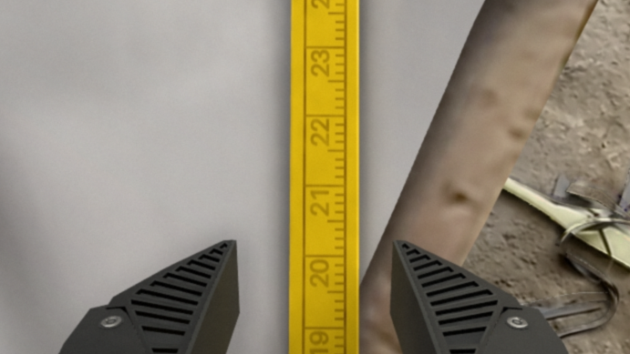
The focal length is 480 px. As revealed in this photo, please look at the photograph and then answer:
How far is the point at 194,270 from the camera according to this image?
13.8cm

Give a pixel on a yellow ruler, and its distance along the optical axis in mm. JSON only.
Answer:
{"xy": [328, 144], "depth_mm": 176}

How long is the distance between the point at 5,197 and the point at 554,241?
2.896ft

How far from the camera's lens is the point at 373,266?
0.19 meters

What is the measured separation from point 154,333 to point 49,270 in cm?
9.4

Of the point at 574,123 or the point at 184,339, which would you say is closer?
the point at 184,339

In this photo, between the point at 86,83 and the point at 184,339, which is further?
the point at 86,83

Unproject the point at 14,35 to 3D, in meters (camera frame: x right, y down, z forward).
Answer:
(-0.115, -0.054, 0.183)

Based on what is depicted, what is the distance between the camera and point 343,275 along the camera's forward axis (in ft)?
0.57

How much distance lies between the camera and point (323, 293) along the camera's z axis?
174 millimetres

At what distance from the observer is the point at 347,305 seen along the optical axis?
6.83 inches

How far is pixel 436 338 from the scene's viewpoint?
0.11 m

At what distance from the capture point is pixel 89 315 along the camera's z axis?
117 mm

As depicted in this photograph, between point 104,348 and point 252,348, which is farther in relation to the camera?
point 252,348

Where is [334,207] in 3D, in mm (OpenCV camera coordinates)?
(7, 11, 175)

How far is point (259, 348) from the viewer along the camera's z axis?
0.18 metres

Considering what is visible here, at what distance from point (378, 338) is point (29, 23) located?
0.594 ft

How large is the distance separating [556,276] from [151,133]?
2.821 feet
